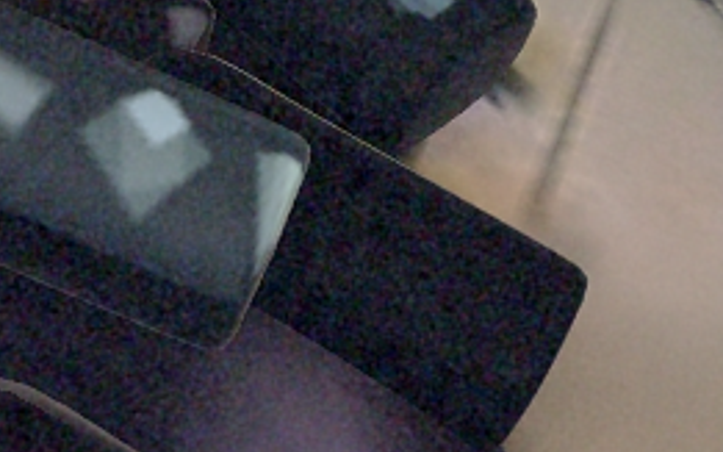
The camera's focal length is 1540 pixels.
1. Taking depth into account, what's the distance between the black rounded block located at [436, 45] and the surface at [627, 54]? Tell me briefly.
Roughly 5.6 inches in a straight line.
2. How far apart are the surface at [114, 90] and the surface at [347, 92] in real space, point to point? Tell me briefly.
Somewhere around 6.1 inches.
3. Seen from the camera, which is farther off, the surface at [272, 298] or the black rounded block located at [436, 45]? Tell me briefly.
The black rounded block located at [436, 45] is the more distant one.
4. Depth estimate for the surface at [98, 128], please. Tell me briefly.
Close to 15.0 inches.
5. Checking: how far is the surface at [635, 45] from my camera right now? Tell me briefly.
It's 25.4 inches away.
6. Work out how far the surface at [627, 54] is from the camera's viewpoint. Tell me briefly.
Looks like 25.2 inches.
